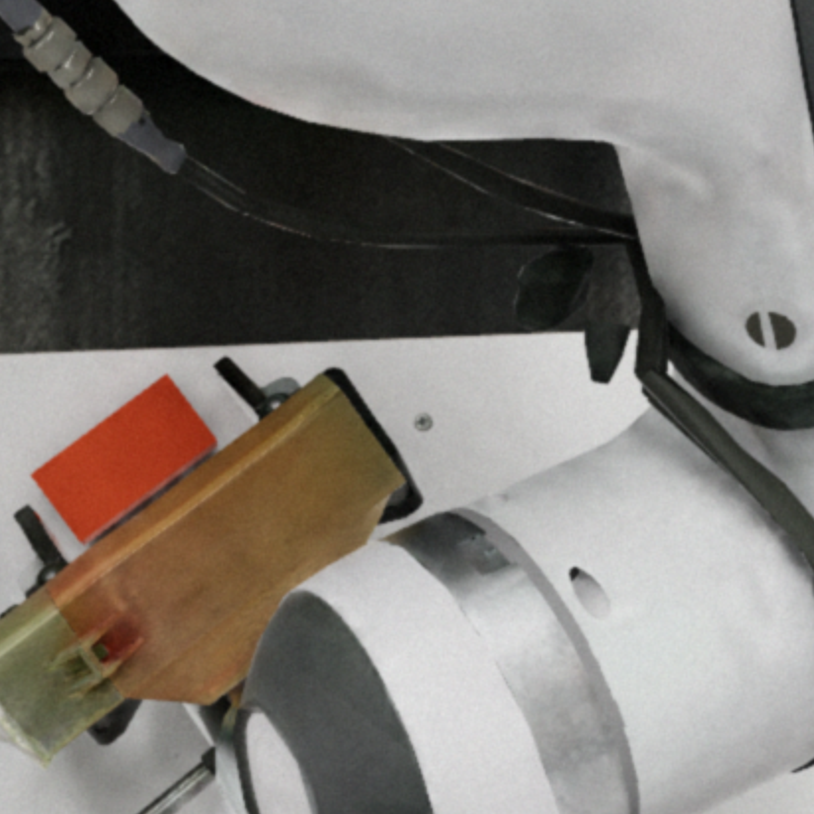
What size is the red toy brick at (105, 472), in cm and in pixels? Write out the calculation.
Physical span ~ 6.4 cm
Edges: (57, 509), (193, 407)
Apparent span = sqrt((193 - 57)**2 + (509 - 407)**2) = 170 px
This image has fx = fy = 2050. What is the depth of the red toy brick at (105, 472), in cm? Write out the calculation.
Distance = focal length * physical span / apparent span = 2050 * 6.4 / 170 = 77.2 cm
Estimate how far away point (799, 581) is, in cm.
48.5
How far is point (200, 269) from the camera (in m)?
1.662
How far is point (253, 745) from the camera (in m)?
0.509
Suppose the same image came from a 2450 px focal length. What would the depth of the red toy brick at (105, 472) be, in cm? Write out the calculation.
Distance = focal length * physical span / apparent span = 2450 * 6.4 / 170 = 92.2 cm
